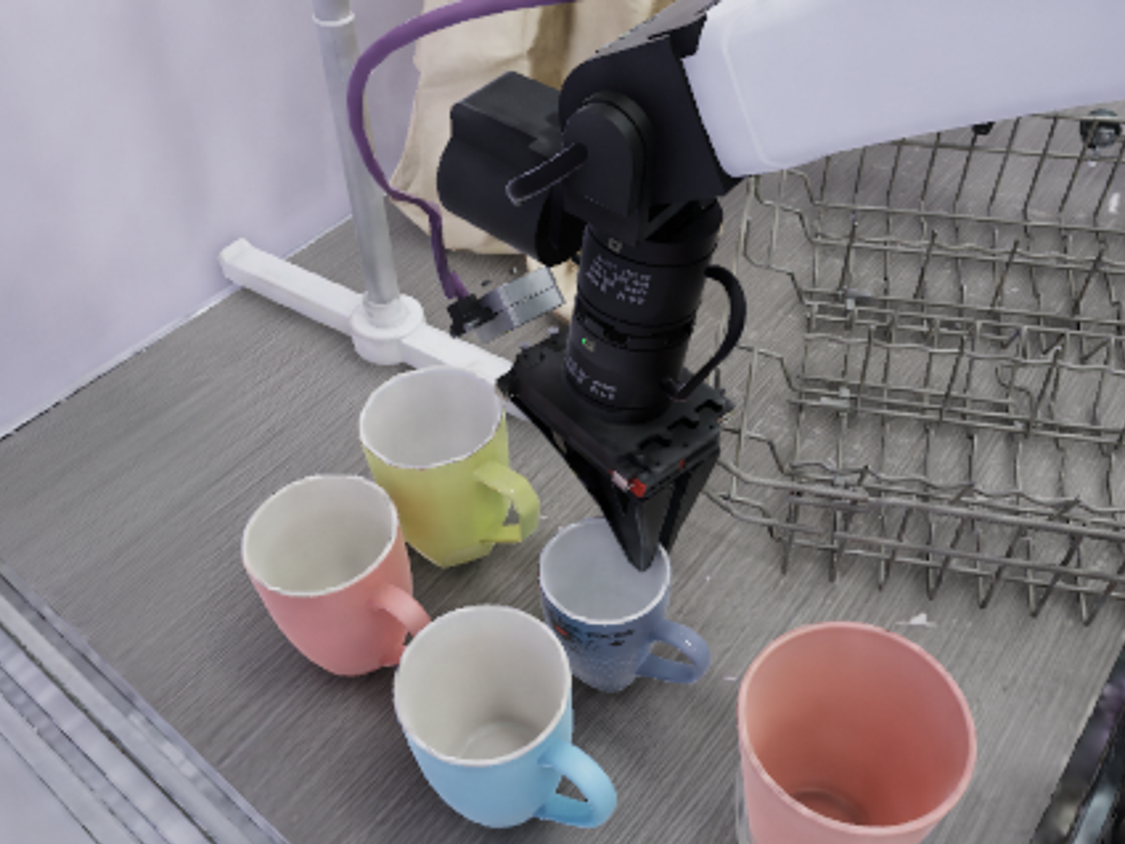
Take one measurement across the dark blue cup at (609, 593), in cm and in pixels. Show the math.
Physical size ≈ 9.6 cm
Endpoints: (577, 521), (646, 677)
Size in the image = √((646 − 577)² + (677 − 521)²) = 171 px
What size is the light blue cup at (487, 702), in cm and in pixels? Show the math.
Physical size ≈ 10.9 cm
Endpoints: (455, 611), (529, 817)
Size in the image = √((529 − 455)² + (817 − 611)²) = 219 px
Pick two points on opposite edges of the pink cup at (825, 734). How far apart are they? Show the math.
Physical size ≈ 8.8 cm
Endpoints: (739, 734), (976, 734)
Size in the image = 976 − 739 = 237 px
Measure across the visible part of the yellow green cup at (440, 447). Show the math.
Physical size ≈ 12.5 cm
Endpoints: (413, 370), (480, 557)
Size in the image = √((480 − 413)² + (557 − 370)²) = 199 px
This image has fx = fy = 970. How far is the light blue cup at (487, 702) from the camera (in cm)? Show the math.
Distance = focal length × physical size ÷ size in the image = 970 × 10.9 ÷ 219 = 48.3 cm
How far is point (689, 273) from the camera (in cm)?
40.5
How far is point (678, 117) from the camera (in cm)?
32.8
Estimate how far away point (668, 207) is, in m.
0.38
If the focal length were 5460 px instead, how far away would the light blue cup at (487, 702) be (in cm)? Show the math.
Distance = focal length × physical size ÷ size in the image = 5460 × 10.9 ÷ 219 = 271.8 cm
